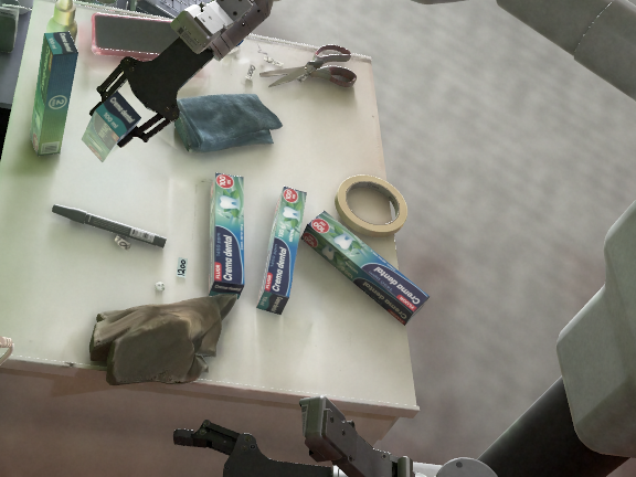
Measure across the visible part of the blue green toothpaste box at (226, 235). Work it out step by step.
True size ≈ 4.5 cm
Edges: (209, 235), (244, 235)
Size in the image = 244 - 209 = 35 px
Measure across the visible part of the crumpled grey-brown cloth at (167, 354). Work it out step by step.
True size ≈ 9.6 cm
Edges: (160, 303), (171, 384)
Size in the image = sqrt((171 - 160)^2 + (384 - 303)^2) = 82 px
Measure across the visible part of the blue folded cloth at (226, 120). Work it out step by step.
True size ≈ 15.5 cm
Edges: (175, 127), (276, 115)
Size in the image = sqrt((276 - 175)^2 + (127 - 115)^2) = 102 px
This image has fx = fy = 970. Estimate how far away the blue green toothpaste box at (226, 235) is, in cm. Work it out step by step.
Distance from the camera = focal length * true size / size in the image = 970 * 4.5 / 35 = 124.7 cm
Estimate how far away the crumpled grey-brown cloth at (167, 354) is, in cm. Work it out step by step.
Distance from the camera = focal length * true size / size in the image = 970 * 9.6 / 82 = 113.6 cm
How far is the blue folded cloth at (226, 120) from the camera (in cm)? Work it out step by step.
Distance from the camera = focal length * true size / size in the image = 970 * 15.5 / 102 = 147.4 cm
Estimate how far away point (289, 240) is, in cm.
126.4
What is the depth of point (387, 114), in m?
2.939
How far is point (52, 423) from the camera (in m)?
1.250
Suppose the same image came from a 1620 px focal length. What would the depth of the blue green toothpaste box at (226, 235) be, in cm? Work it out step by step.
Distance from the camera = focal length * true size / size in the image = 1620 * 4.5 / 35 = 208.3 cm
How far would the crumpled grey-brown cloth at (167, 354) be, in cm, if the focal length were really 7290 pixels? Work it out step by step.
Distance from the camera = focal length * true size / size in the image = 7290 * 9.6 / 82 = 853.5 cm
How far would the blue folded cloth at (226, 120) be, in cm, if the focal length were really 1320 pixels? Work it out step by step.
Distance from the camera = focal length * true size / size in the image = 1320 * 15.5 / 102 = 200.6 cm
